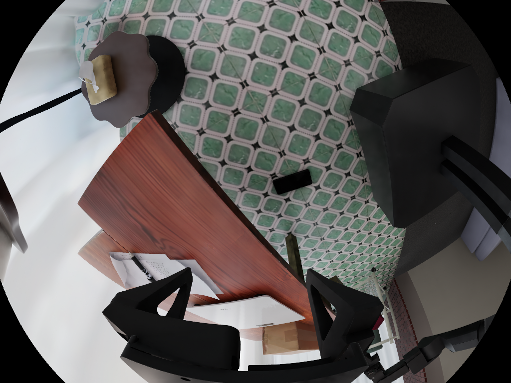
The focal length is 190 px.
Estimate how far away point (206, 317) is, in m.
0.458
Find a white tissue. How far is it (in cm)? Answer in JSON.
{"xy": [87, 70], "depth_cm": 25.9}
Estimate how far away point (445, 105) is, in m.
0.328
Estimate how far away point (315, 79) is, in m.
0.541
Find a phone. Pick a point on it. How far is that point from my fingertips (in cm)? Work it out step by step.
Where the fingertips would meet: pixel (248, 276), depth ≈ 14.5 cm
Phone: pixel (284, 184), depth ≈ 78.8 cm
Ahead = object depth - fingertip depth = 78.8 - 14.5 = 64.3 cm
Right of the fingertips ≈ 12.8 cm
Down from the fingertips ≈ -10.2 cm
Distance = √(ahead² + right² + down²) = √(64.3² + 12.8² + (-10.2)²) = 66.4 cm
